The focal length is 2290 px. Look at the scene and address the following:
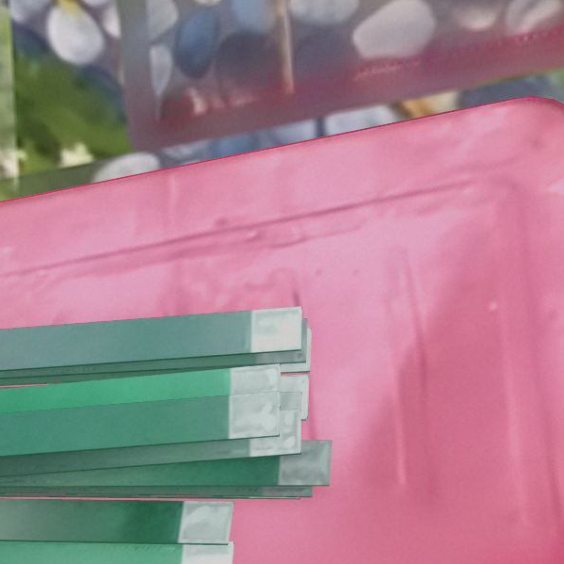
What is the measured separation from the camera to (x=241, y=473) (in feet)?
2.641

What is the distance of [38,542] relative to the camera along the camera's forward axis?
820 mm

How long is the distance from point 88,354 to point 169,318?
3.3 centimetres

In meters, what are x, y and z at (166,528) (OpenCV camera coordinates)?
(-0.041, 0.087, 0.808)

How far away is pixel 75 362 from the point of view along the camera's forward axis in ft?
2.747

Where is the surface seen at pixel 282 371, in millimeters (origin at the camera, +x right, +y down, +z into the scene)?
(0, 32, 820)

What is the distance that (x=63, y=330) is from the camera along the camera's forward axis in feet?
2.766

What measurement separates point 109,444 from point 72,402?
24 mm

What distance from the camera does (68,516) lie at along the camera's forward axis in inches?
32.27

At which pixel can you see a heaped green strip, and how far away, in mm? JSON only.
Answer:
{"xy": [292, 491], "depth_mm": 800}

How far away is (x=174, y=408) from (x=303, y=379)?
0.047 metres

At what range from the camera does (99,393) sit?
828 mm

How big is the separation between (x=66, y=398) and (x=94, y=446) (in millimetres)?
24

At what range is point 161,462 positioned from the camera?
2.663ft

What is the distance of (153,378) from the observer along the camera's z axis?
82.5 centimetres
